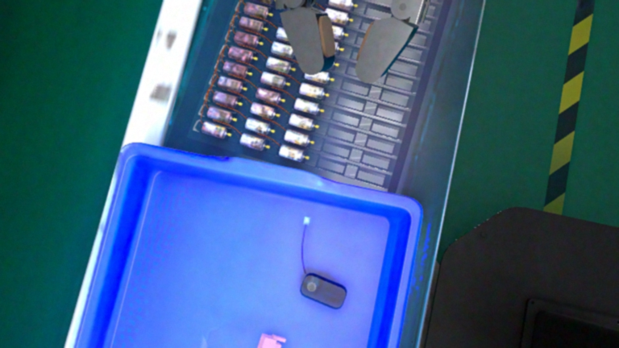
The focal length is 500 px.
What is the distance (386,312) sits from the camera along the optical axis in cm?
46.6

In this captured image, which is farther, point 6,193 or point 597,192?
point 597,192

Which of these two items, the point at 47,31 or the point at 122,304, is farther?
the point at 47,31

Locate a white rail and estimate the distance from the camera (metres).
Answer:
[141,123], 0.539 metres

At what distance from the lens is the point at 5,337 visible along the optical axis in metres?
0.516

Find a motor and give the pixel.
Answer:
[306,106]

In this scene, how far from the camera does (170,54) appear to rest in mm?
549

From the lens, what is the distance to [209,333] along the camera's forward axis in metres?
0.500

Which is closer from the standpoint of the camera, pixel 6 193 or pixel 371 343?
pixel 371 343

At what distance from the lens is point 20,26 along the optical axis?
1.866ft

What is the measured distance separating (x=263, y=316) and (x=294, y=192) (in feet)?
0.419

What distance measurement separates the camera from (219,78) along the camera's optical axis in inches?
20.08

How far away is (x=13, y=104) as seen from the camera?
555 millimetres

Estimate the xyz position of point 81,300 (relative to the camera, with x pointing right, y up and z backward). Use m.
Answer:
(-0.211, -0.117, -0.465)

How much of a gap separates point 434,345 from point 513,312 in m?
0.166

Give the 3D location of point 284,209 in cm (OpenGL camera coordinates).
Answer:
(-2.6, -3.7, -51.5)

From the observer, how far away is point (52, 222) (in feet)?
1.744

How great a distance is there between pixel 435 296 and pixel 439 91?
0.573 m

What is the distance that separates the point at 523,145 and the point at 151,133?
1.023 meters
